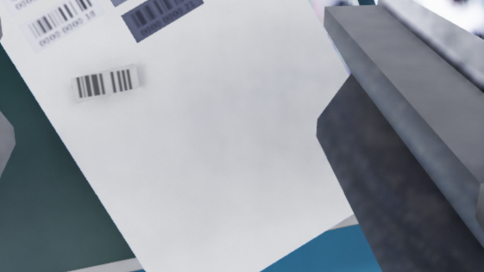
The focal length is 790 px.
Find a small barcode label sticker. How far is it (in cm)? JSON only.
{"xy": [110, 85], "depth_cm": 21.1}
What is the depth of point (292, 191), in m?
0.226
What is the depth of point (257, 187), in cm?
22.4
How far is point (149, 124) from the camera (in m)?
0.217
